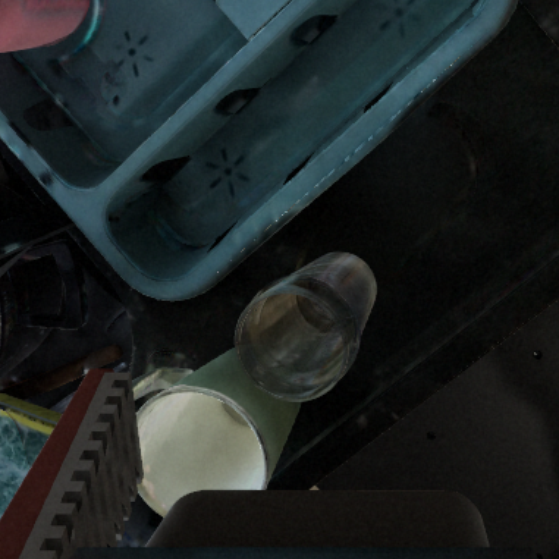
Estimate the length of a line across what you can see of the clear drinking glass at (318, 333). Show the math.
Physical span ≈ 6.7 cm
Edges: (268, 283), (350, 365)
Span in pixels = √((350 - 268)² + (365 - 283)²) = 116 px
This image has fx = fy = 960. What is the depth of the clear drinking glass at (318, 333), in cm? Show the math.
Depth = focal length · physical span / span in pixels = 960 · 6.7 / 116 = 55.4 cm
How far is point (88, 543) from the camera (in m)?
0.128
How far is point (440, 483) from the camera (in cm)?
131.2
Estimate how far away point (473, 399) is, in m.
1.282
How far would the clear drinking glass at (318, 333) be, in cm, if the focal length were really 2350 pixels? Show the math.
Depth = focal length · physical span / span in pixels = 2350 · 6.7 / 116 = 135.7 cm
